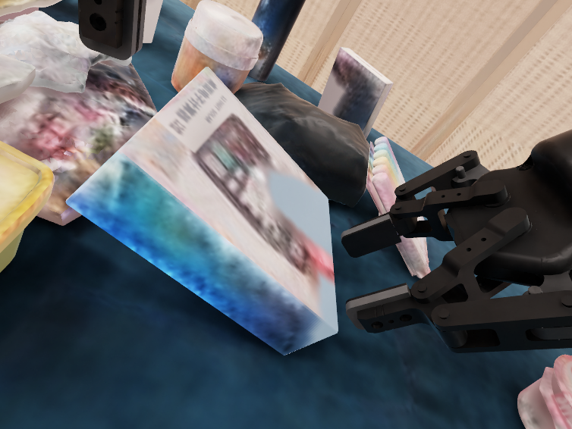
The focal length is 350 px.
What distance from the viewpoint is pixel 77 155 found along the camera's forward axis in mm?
197

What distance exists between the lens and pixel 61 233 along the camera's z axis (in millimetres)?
191

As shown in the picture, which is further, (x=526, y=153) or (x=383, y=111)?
(x=383, y=111)

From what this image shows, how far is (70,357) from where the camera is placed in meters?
0.153

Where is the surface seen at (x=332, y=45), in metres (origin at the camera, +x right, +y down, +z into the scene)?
(0.158, -0.572, 1.185)

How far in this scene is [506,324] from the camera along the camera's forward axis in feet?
0.493

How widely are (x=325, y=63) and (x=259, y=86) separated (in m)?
0.949

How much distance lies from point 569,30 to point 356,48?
1.859 feet

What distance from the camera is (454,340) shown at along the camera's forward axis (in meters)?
0.168

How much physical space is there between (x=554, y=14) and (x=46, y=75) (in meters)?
1.193

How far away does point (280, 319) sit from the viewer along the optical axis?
18.4cm

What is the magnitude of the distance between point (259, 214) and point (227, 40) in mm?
206

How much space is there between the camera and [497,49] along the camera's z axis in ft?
3.287

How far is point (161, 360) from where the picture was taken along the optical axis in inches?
6.72

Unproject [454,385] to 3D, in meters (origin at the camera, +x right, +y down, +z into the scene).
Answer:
(0.123, 0.125, 0.258)

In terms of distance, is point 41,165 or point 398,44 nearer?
point 41,165

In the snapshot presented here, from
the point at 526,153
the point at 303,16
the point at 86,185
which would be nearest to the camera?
the point at 86,185

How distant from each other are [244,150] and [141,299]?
0.329ft

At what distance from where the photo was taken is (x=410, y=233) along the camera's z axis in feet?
0.796

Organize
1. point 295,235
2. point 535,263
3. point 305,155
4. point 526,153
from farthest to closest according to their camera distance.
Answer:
point 526,153 → point 305,155 → point 295,235 → point 535,263

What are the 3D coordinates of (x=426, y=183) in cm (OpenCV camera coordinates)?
(9.7, -2.2, 24.1)

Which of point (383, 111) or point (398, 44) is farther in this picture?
point (383, 111)

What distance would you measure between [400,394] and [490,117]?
1.085m
